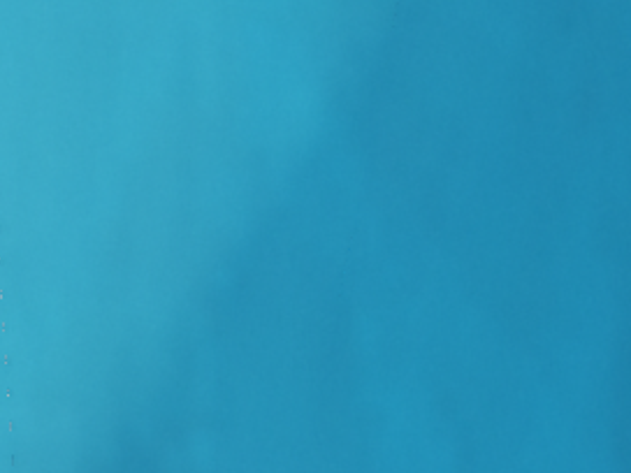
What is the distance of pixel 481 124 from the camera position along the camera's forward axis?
2.64 inches

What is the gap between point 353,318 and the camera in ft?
0.26

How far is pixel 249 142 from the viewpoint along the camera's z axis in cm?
7.5

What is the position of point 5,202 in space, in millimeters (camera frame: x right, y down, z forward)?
(-20, -2, 77)

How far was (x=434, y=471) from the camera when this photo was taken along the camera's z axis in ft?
0.26

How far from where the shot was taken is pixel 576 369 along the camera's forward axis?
66 millimetres

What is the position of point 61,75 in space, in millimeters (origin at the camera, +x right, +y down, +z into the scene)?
(-16, -10, 73)

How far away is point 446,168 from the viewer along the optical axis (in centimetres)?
7.0

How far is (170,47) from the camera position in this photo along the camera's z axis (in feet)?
0.24

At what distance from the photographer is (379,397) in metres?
0.08

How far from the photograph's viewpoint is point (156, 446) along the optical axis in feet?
0.29
